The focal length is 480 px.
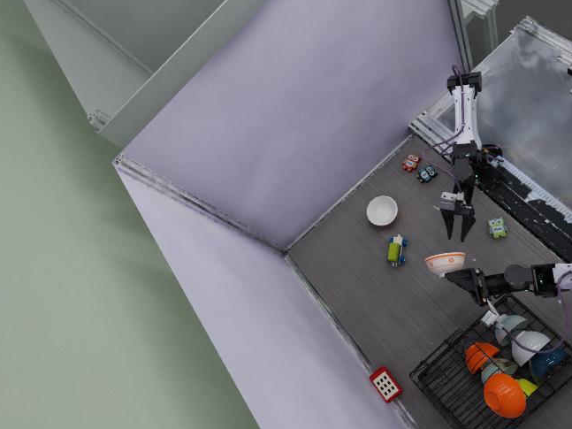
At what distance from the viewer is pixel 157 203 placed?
1.277m

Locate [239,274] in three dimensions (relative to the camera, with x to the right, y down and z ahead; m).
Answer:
(-0.136, 0.174, 1.387)

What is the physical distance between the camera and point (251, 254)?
1.668 metres

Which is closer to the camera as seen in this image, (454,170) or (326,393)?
(326,393)

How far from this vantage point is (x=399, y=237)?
1776 mm

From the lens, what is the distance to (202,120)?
1309mm

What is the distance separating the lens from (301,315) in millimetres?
1604

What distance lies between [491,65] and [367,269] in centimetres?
92.1

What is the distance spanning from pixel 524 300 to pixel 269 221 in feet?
3.002

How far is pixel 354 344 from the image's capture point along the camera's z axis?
1.783 m

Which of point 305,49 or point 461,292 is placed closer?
point 305,49

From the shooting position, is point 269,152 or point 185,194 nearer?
point 185,194

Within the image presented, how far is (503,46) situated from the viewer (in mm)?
1855

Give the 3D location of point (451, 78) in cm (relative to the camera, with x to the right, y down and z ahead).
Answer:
(51.3, -42.3, 148.7)

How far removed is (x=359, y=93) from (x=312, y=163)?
29.7 centimetres

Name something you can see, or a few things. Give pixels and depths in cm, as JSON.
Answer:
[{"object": "orange patterned white bowl", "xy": [432, 262], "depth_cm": 140.5}, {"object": "red toy block", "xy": [389, 382], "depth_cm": 163.3}]

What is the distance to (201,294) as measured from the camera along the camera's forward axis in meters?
1.065

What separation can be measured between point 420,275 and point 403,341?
0.788ft
